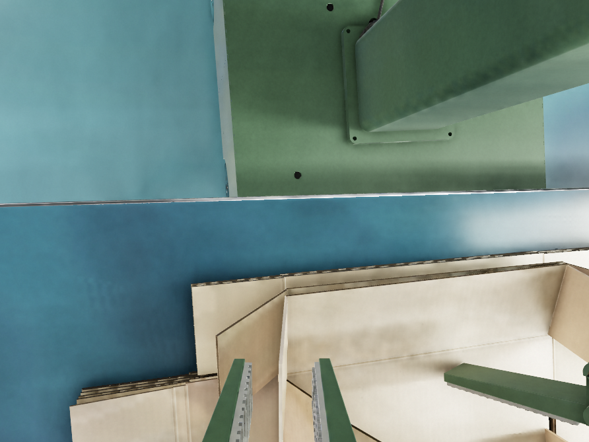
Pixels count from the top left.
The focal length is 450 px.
the surface at (333, 45) camera range: 710 mm
distance from camera to the surface at (372, 204): 278 mm
more distant of the surface at (331, 30) / the surface at (455, 259): the surface at (331, 30)
